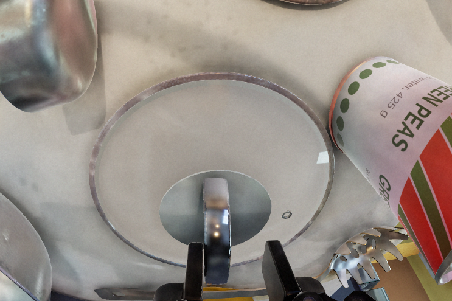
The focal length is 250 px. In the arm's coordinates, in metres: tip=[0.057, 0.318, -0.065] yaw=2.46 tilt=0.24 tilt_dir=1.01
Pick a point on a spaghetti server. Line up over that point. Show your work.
Spaghetti server: at (385, 233)
Where the gripper would land: (226, 212)
Error right in the image ~ 0.179 m
Error up in the image ~ -0.072 m
Image right, in the arm's axes = (cos(yaw), sin(yaw)) = (cos(2.46), sin(2.46)) = (-0.777, 0.630)
Image up, in the arm's axes = (-sin(yaw), cos(yaw)) = (-0.630, -0.777)
Move = error right * image right + error up * image up = 0.179 * (-0.777, 0.630) + (-0.072) * (-0.630, -0.777) = (-0.094, 0.169) m
Goal = tip + move = (0.057, 0.318) + (-0.094, 0.169) = (-0.037, 0.487) m
Distance to move = sqrt((-0.094)**2 + 0.169**2) = 0.193 m
Lined up before the move (within 0.02 m)? 0.193 >= 0.02, so no
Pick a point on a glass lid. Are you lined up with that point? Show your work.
Glass lid: at (145, 164)
Where the gripper would land: (226, 212)
Error right in the image ~ -0.047 m
Error up in the image ~ 0.031 m
Image right, in the arm's axes = (cos(yaw), sin(yaw)) = (cos(2.46), sin(2.46)) = (-0.777, 0.630)
Image up, in the arm's axes = (-sin(yaw), cos(yaw)) = (-0.630, -0.777)
Move = error right * image right + error up * image up = -0.047 * (-0.777, 0.630) + 0.031 * (-0.630, -0.777) = (0.017, -0.054) m
Goal = tip + move = (0.057, 0.318) + (0.017, -0.054) = (0.074, 0.264) m
Distance to move = sqrt(0.017**2 + (-0.054)**2) = 0.057 m
Lined up (within 0.02 m)? 0.057 >= 0.02, so no
